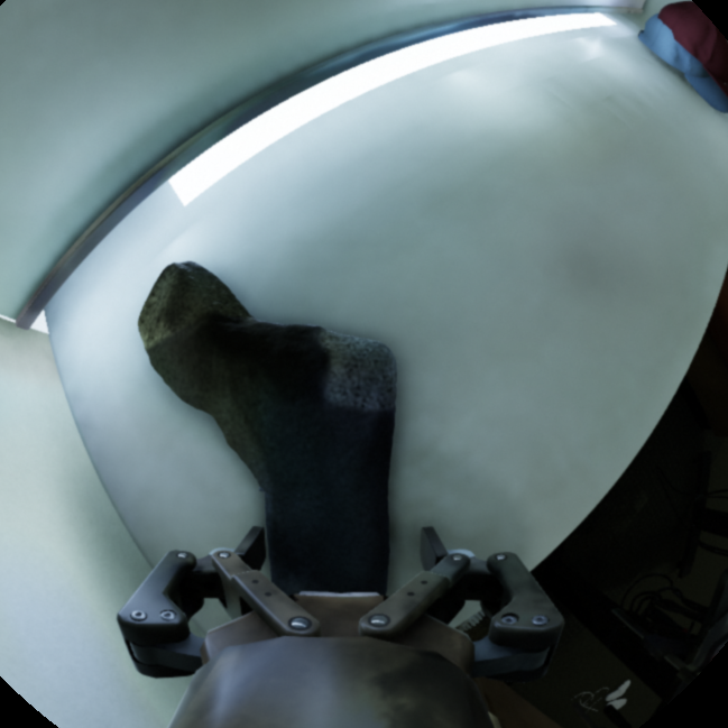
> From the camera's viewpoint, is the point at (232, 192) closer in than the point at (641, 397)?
No
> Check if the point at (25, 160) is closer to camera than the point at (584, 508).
Yes
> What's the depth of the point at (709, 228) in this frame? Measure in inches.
It's about 7.9 inches away.
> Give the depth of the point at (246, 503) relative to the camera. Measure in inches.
The depth is 7.4 inches.
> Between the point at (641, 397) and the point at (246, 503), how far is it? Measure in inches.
The distance is about 11.0 inches.
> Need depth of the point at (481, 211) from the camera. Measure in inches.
It's 8.2 inches away.
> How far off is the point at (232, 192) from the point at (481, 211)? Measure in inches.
approx 7.5 inches
